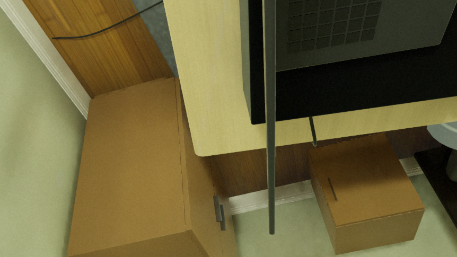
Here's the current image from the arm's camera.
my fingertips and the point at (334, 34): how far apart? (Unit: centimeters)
Close to 41.4 cm.
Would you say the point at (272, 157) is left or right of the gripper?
Right!
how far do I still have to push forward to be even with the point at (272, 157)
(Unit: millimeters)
About 121 mm along the axis.
